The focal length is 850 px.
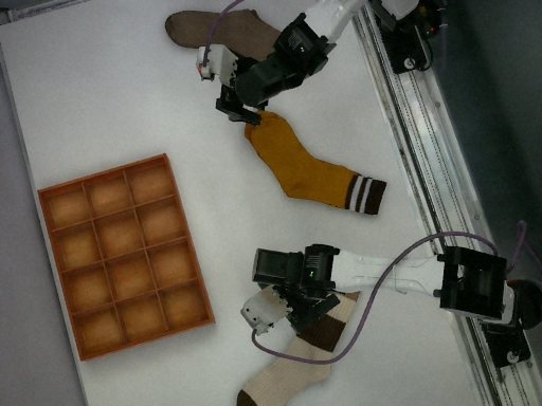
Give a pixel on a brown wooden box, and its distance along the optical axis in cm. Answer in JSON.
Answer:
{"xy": [111, 224], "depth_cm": 167.1}

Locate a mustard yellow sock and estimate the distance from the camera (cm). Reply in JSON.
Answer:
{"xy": [303, 177], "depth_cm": 168.3}

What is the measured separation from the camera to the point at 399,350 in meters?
1.622

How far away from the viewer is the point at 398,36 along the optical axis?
1710 mm

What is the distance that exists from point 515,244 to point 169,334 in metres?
0.688

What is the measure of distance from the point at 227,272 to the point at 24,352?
0.441m

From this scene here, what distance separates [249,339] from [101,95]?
58.1cm

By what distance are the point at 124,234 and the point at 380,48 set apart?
0.642 m

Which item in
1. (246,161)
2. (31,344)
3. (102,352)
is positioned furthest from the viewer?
(246,161)

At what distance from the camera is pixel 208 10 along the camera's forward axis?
1.765 m

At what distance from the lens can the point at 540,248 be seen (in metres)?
1.651

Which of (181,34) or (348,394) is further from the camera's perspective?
(181,34)

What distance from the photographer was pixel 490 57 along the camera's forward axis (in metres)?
1.728

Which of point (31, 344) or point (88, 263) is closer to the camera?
point (31, 344)

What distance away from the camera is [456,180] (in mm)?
1684

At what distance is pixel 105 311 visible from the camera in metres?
1.638

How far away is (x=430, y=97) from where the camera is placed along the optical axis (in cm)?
171.8

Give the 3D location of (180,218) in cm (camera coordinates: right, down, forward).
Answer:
(-17.8, 3.0, 167.0)

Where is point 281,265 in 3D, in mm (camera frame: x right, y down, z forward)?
(16, 102, 1373)
